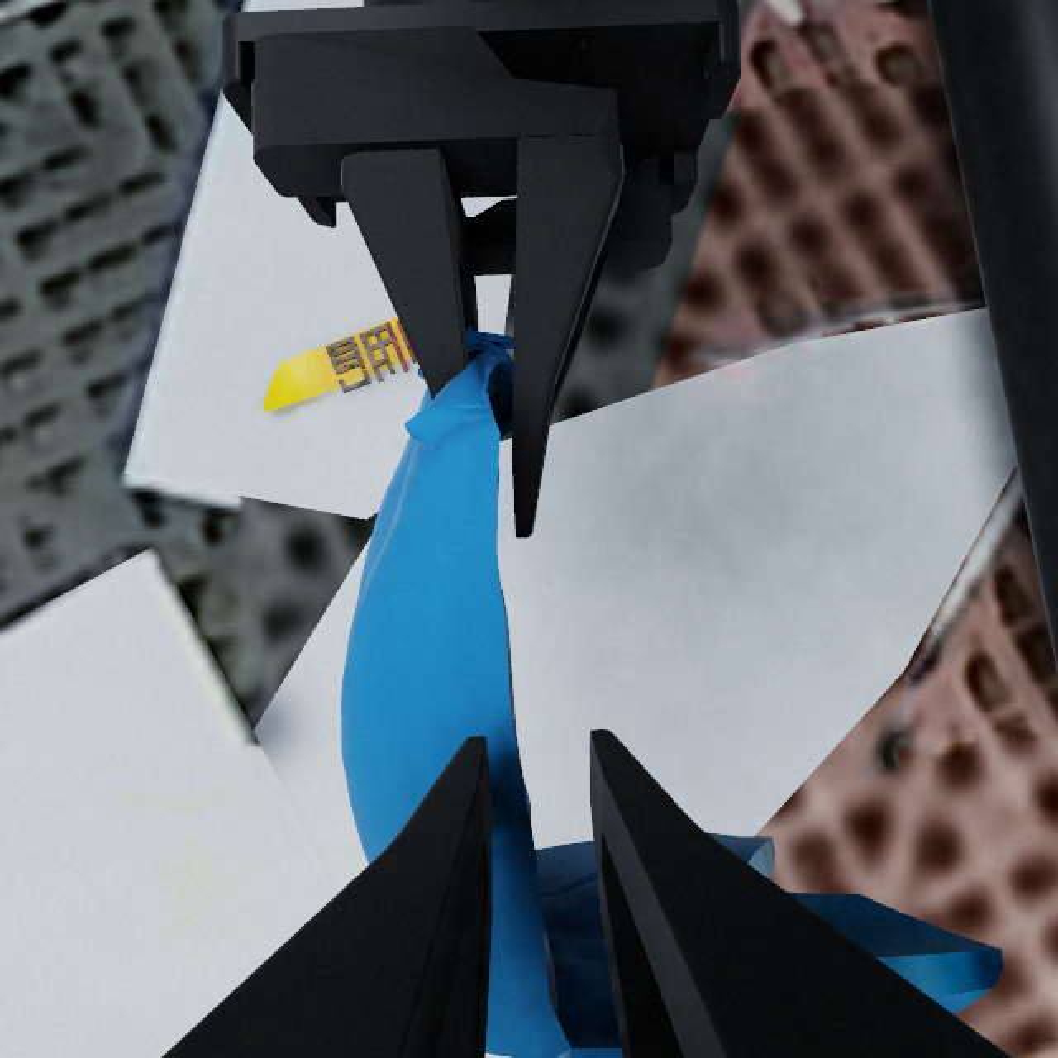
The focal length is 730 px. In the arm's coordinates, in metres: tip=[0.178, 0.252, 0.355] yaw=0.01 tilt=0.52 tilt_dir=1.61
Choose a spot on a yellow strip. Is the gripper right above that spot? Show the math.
Yellow strip: at (351, 349)
Going straight down, the gripper lands at: (538, 649)
Gap right in the picture ≈ -0.090 m
Gap up in the picture ≈ 0.158 m
Picture right, in the arm's axes = (cos(yaw), sin(yaw)) = (cos(0.01), sin(0.01)) = (1.000, 0.010)
Picture up, in the arm's axes = (-sin(yaw), cos(yaw)) = (-0.010, 1.000)
Move = gap right × picture right + gap up × picture up = -0.090 × (1.000, 0.010) + 0.158 × (-0.010, 1.000) = (-0.092, 0.157) m
Goal = tip + move = (0.178, 0.252) + (-0.092, 0.157) = (0.086, 0.409) m
Distance to move = √((-0.092)² + 0.157²) = 0.182 m
Lined up (within 0.02 m)? 0.182 ≥ 0.02, so no
